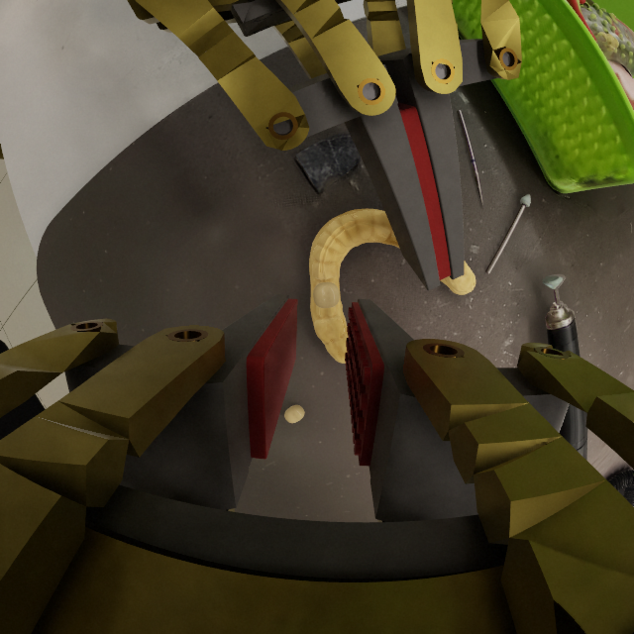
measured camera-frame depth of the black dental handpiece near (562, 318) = 4.6 inches
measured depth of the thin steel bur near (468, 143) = 4.6 inches
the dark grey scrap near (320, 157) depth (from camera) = 4.8 inches
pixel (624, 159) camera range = 2.5 inches
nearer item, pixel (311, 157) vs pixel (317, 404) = pixel (311, 157)
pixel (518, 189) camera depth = 4.8 inches
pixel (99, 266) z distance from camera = 5.4 inches
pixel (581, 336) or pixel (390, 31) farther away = pixel (581, 336)
